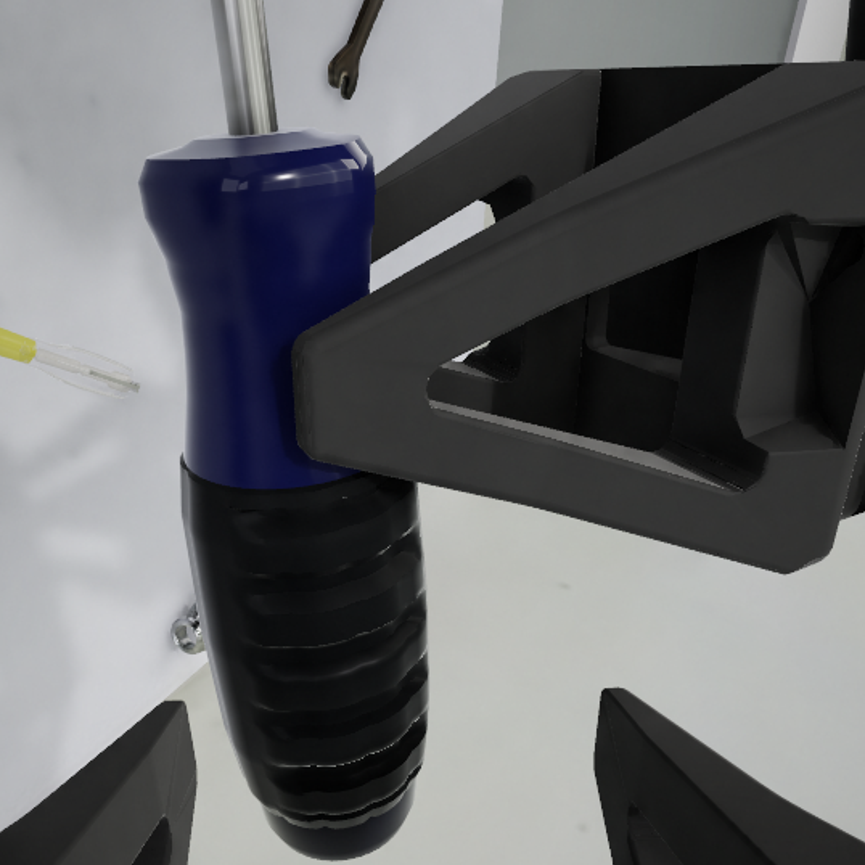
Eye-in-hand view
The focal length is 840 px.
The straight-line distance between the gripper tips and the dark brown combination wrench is 41.6cm.
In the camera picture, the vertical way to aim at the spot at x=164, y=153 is up.
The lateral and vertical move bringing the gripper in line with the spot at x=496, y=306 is 1.1cm right and 5.5cm up.
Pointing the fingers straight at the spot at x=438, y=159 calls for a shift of 0.8cm right and 6.7cm up.
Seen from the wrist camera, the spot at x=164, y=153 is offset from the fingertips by 2.7cm left.
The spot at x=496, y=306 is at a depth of 9.7cm.
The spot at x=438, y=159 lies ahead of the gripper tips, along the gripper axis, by 5.4cm.
